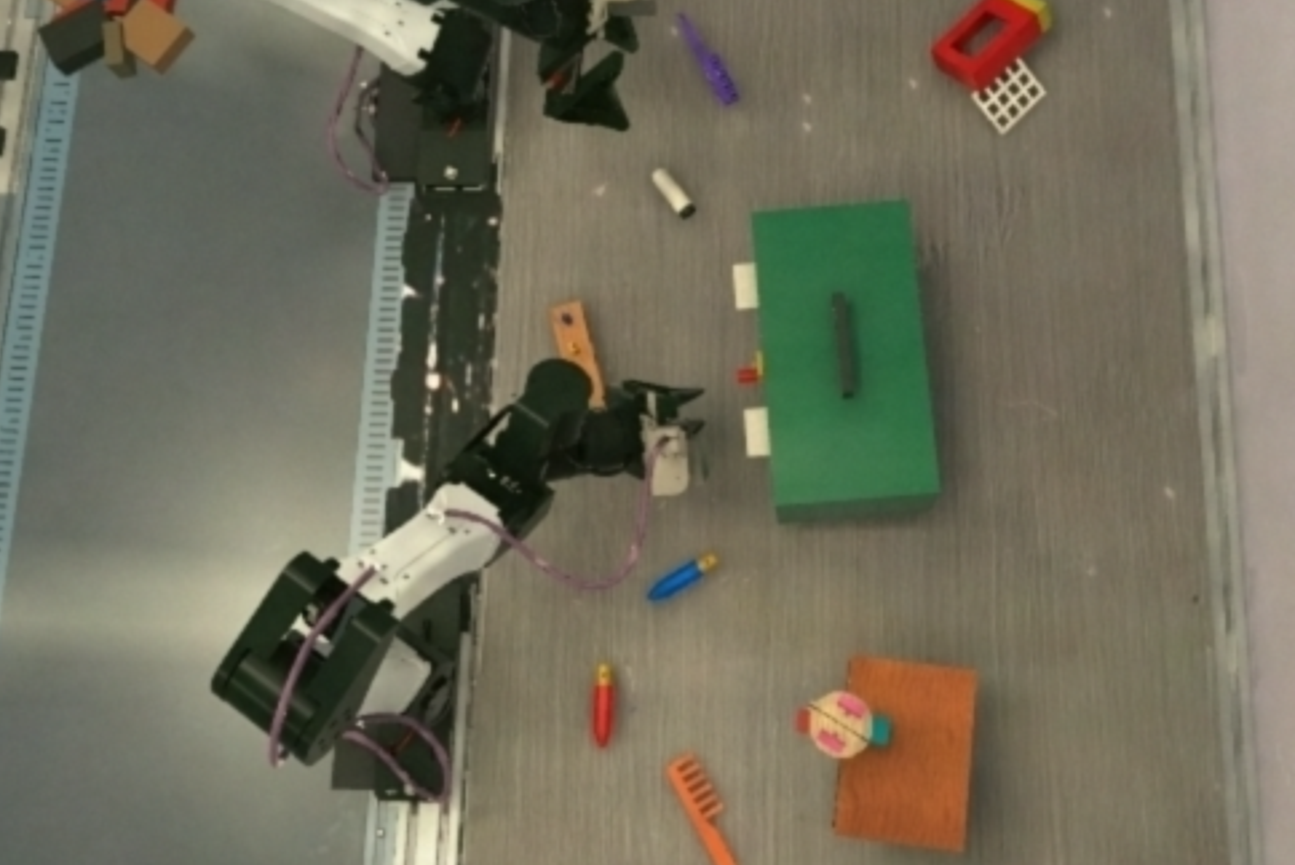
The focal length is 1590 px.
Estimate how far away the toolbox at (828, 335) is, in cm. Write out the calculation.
Real size ≈ 29.7 cm
Edge pixels: (815, 206), (848, 519)
Size in pixels = sqrt((848 - 815)^2 + (519 - 206)^2) = 315 px
Distance = focal length * real size / size in pixels = 1590 * 29.7 / 315 = 149.9 cm
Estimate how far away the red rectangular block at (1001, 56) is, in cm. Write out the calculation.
Real size ≈ 11.6 cm
Edge pixels: (971, 87), (1048, 10)
Size in pixels = sqrt((1048 - 971)^2 + (87 - 10)^2) = 109 px
Distance = focal length * real size / size in pixels = 1590 * 11.6 / 109 = 169.2 cm
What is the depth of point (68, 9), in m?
1.742
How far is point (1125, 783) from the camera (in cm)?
147.5
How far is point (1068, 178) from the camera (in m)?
1.647
